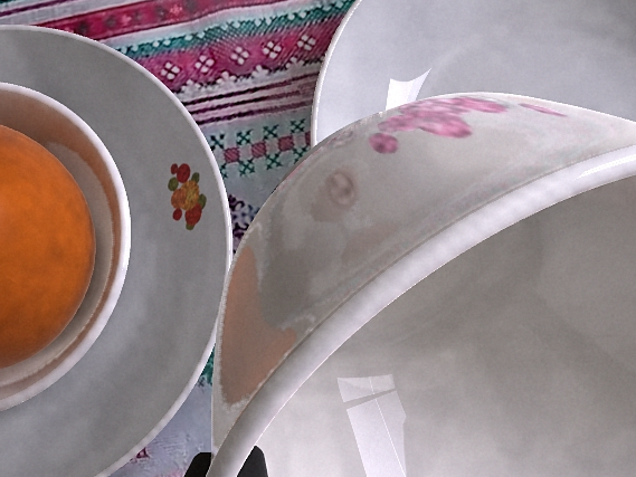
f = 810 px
Estimate how far from the lens the spot at (x=585, y=164) is. Answer in a sentence.
The spot at (x=585, y=164) lies at roughly 3.4 inches from the camera.
Which one is less deep in the scene, the spot at (x=167, y=322) or the spot at (x=591, y=185)? Answer in a sentence.
Looking at the spot at (x=167, y=322) and the spot at (x=591, y=185), what sits nearer the lens is the spot at (x=591, y=185).
Of the spot at (x=542, y=140) and the spot at (x=537, y=217), is the latter farther from the camera? Return a boolean.
True
How far into the scene is the spot at (x=485, y=278), counting from the camera? Answer in a sentence.
The spot at (x=485, y=278) lies at roughly 6.9 inches from the camera.
